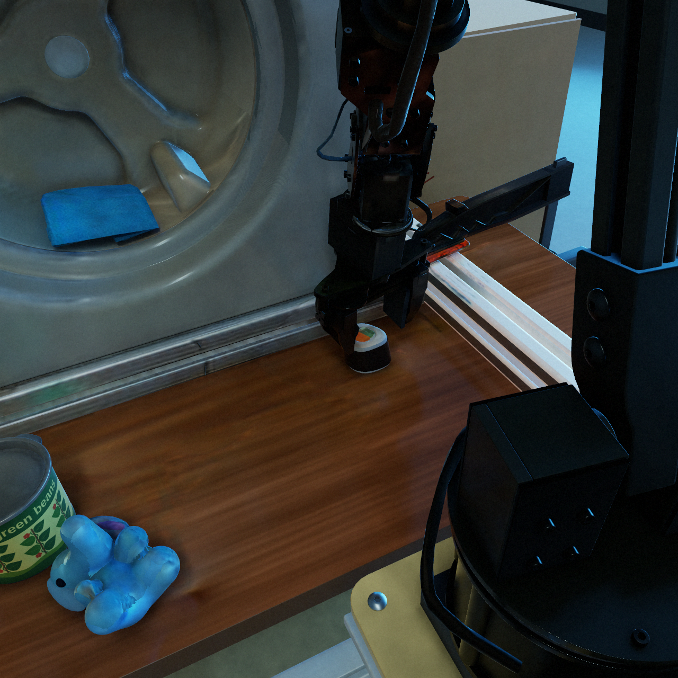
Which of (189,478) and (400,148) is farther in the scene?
(189,478)

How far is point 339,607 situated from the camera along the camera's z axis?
3.131ft

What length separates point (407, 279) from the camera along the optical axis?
0.453 metres

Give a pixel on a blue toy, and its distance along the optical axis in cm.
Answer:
[113,580], 31.5 cm

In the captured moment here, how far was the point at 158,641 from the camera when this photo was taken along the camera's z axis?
32.2 centimetres

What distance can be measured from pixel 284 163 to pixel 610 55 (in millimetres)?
304

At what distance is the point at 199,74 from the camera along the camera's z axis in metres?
0.485

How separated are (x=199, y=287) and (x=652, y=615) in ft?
1.150

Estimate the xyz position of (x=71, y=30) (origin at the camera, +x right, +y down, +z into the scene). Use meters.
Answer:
(-0.184, -0.212, 0.419)

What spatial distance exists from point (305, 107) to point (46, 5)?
0.607 ft

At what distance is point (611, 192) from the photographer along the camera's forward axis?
6.01 inches

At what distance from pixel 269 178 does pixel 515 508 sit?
33.1 centimetres

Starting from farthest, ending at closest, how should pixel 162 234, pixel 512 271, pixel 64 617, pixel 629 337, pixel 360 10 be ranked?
1. pixel 512 271
2. pixel 162 234
3. pixel 64 617
4. pixel 360 10
5. pixel 629 337

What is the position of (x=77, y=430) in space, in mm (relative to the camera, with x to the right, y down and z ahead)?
(-190, 66, 444)

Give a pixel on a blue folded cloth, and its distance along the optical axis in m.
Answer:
[103,213], 0.447 m

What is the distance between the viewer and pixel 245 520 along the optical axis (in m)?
0.377

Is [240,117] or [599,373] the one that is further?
[240,117]

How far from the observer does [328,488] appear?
1.291 feet

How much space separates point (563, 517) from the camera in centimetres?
17.0
